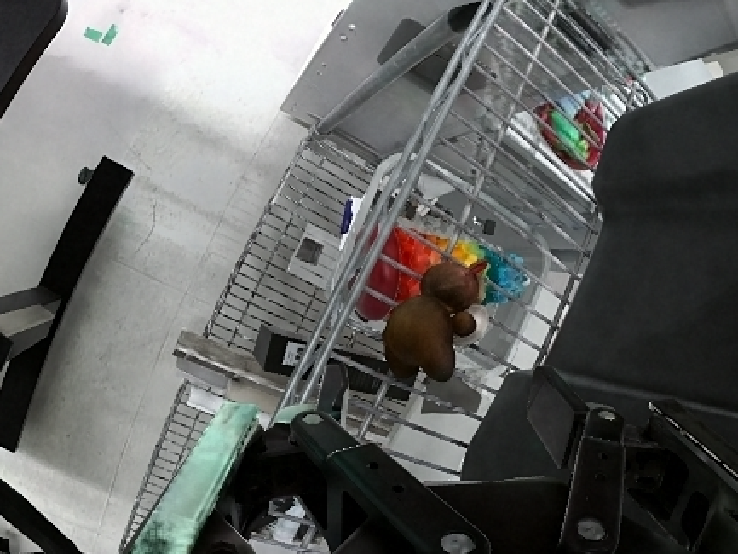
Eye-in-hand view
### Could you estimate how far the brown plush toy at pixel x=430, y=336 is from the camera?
0.211 m

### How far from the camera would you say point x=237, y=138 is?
0.909 m

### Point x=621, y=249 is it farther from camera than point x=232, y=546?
yep

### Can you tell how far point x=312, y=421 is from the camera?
0.114 m

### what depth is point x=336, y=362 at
0.737 m

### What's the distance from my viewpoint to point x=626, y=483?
0.111 m

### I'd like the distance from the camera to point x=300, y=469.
0.110 m

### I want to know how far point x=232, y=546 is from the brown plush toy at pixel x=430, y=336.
0.154 m

